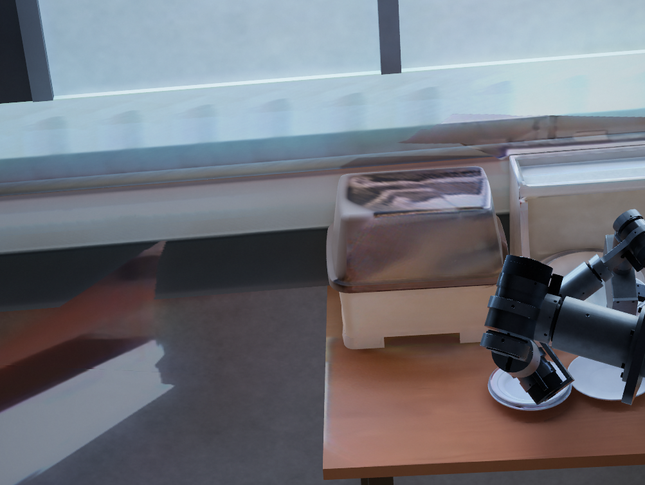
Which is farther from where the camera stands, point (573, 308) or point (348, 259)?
point (348, 259)

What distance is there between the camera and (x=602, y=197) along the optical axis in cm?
334.9

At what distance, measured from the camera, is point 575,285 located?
277.7cm

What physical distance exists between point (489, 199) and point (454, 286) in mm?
179

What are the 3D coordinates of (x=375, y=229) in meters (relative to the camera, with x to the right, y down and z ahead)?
(0.101, -0.024, 3.125)

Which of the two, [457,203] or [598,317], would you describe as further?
[457,203]

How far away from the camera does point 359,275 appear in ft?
10.30

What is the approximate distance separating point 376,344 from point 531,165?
0.48 meters

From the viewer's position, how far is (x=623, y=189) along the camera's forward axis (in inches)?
126.13

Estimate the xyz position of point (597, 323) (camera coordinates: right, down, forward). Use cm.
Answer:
(40.8, 12.0, 244.1)

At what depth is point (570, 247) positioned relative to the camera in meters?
3.41

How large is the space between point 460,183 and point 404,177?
0.11m

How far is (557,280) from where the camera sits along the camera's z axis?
2498 mm

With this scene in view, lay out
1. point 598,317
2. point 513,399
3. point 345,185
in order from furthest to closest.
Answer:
1. point 345,185
2. point 513,399
3. point 598,317

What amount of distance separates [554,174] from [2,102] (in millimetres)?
1101

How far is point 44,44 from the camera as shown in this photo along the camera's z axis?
3.19m

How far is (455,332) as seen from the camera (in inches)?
126.79
